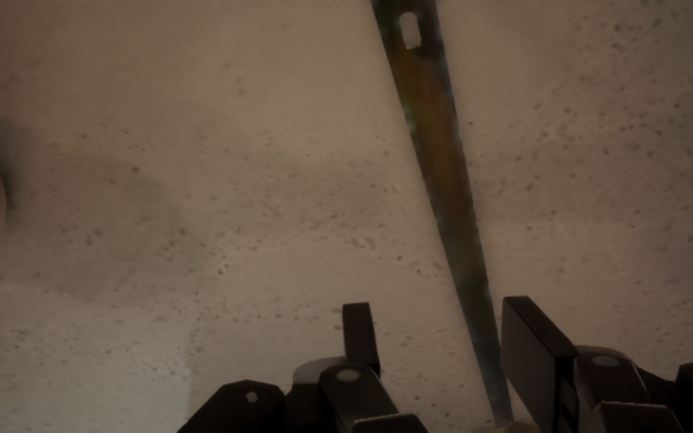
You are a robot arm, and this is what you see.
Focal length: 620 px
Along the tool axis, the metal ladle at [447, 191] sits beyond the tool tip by 98 mm.
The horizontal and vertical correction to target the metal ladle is 23 mm right and 18 mm up.
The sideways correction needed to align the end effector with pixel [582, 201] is 83 mm right.
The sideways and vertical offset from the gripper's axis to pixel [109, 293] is 132 mm left and 36 mm down.
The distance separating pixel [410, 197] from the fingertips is 104 mm.
